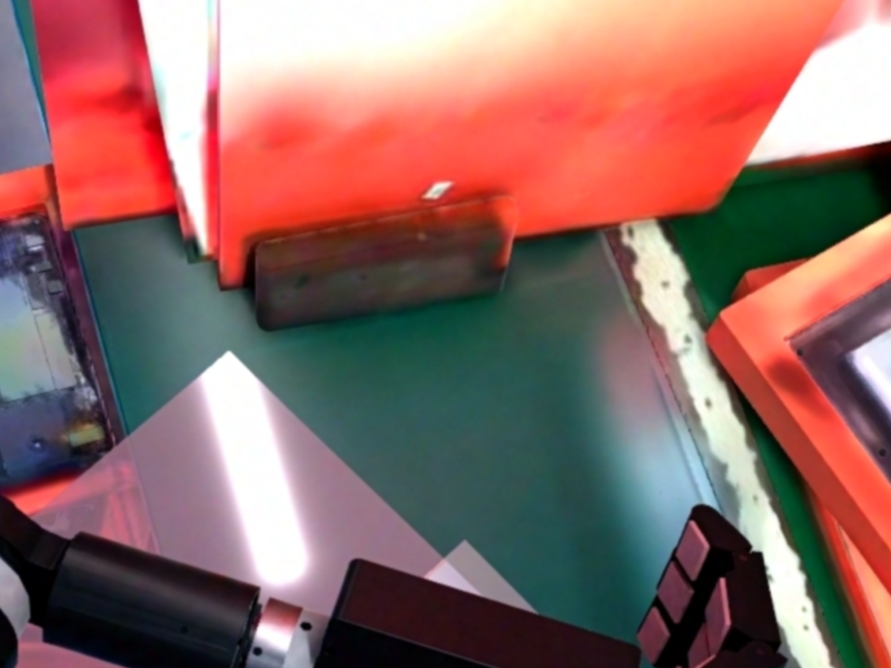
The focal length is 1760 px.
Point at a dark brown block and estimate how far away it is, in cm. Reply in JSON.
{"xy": [396, 246], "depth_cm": 101.6}
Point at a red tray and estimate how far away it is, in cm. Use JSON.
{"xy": [869, 605], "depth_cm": 100.8}
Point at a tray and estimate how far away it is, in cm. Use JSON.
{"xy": [816, 455], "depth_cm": 100.7}
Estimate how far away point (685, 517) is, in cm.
105.1
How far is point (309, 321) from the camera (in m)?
1.06
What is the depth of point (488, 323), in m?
1.08
